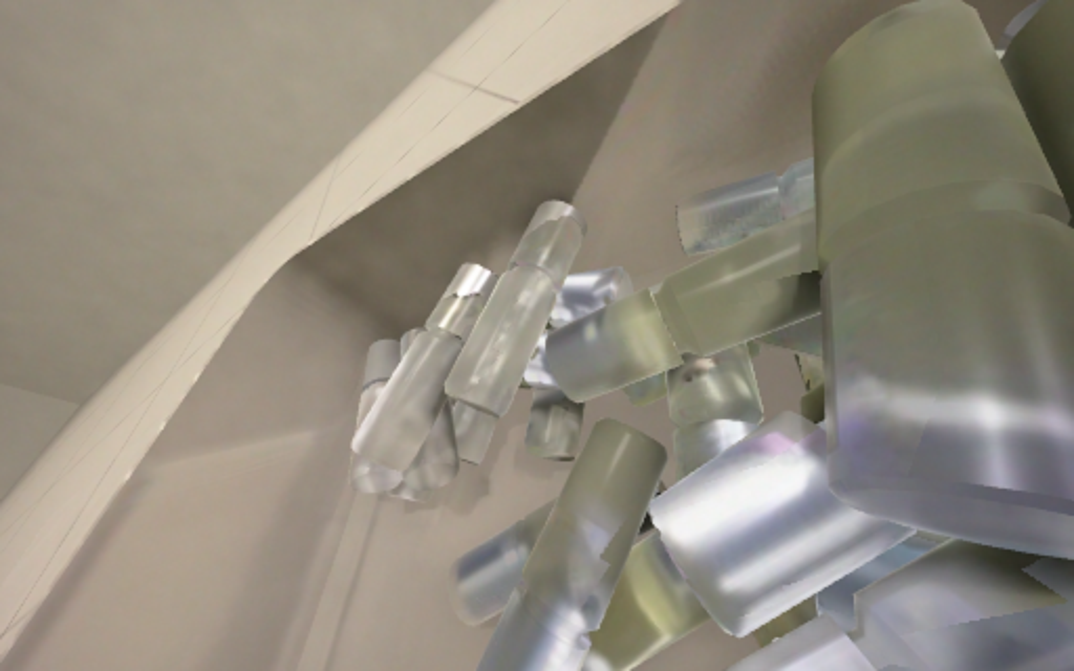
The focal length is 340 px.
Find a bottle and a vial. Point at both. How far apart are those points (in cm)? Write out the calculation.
Bottle: at (628, 466), depth: about 7.8 cm
Vial: at (485, 370), depth: about 9.2 cm
Gap in the image plane: about 4.0 cm
Depth gap = 9.2 - 7.8 = 1.4 cm
Distance = sqrt(gap in the image plane^2 + depth gap^2) = sqrt(4.0^2 + 1.4^2) = 4.2 cm
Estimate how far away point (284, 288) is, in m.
0.173
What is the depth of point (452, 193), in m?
0.130
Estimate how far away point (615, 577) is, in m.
0.074
